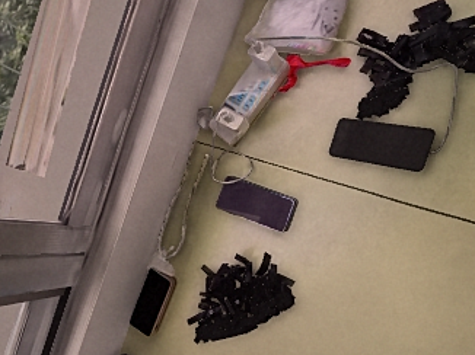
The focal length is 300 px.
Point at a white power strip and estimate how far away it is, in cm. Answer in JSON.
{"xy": [251, 90], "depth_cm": 62.4}
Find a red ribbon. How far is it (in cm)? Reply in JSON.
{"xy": [292, 61], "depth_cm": 60.3}
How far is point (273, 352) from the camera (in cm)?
58.6
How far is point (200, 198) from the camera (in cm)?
69.2
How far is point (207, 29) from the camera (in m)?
0.613
